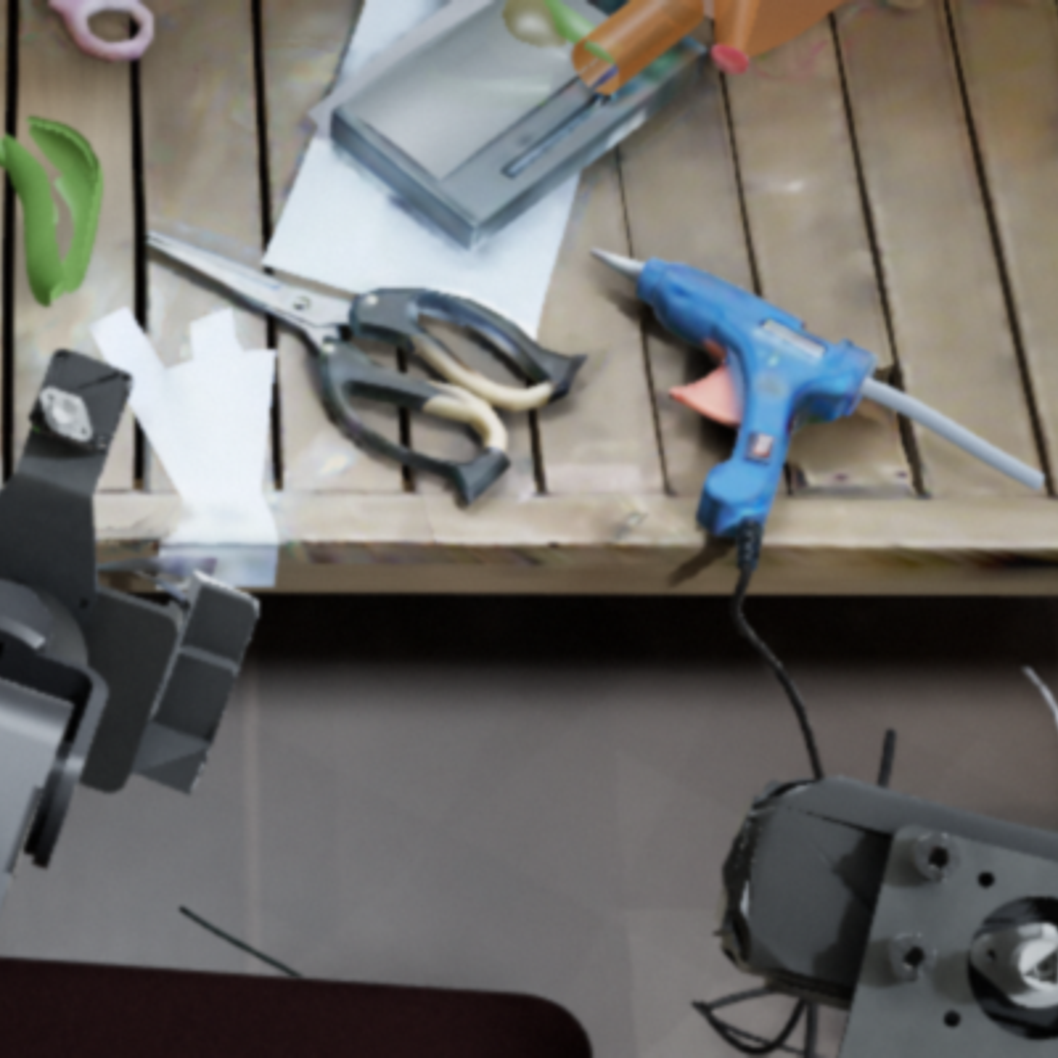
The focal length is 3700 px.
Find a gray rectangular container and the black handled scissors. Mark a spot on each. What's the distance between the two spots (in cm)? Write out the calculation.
Gray rectangular container: pixel (408, 109), depth: about 154.3 cm
Black handled scissors: pixel (551, 368), depth: about 148.5 cm
Difference in the image plane: about 12.4 cm
Depth difference = 154.3 - 148.5 = 5.8 cm
Straight-line distance = sqrt(difference in the image plane^2 + depth difference^2) = sqrt(12.4^2 + 5.8^2) = 13.7 cm
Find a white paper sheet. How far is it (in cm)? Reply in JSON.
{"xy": [511, 271], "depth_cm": 152.7}
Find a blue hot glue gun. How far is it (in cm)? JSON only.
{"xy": [763, 390], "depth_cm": 146.7}
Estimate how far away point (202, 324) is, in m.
1.499
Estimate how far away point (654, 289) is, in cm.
150.2
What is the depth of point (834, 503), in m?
1.469
